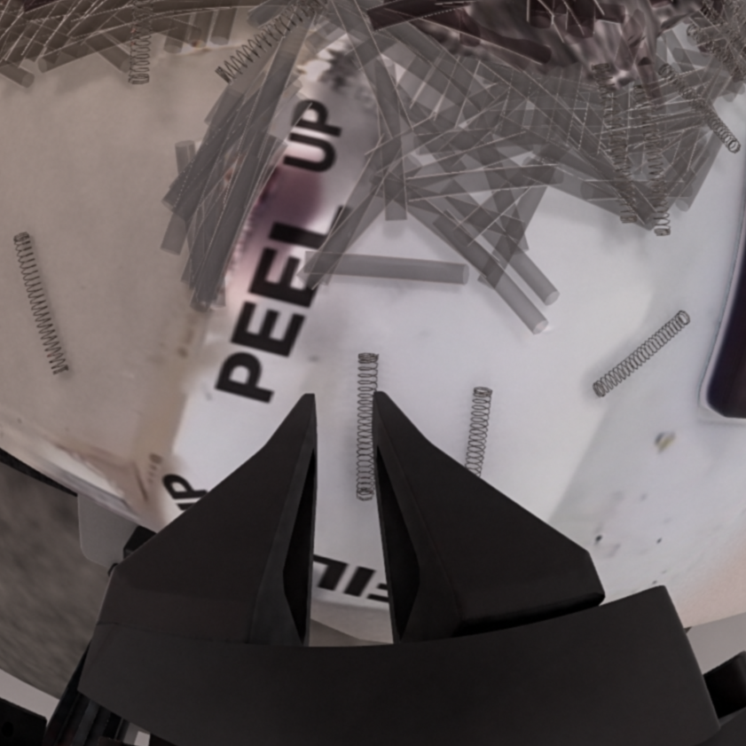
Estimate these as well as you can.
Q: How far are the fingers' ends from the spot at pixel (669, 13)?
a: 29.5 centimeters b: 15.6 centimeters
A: b
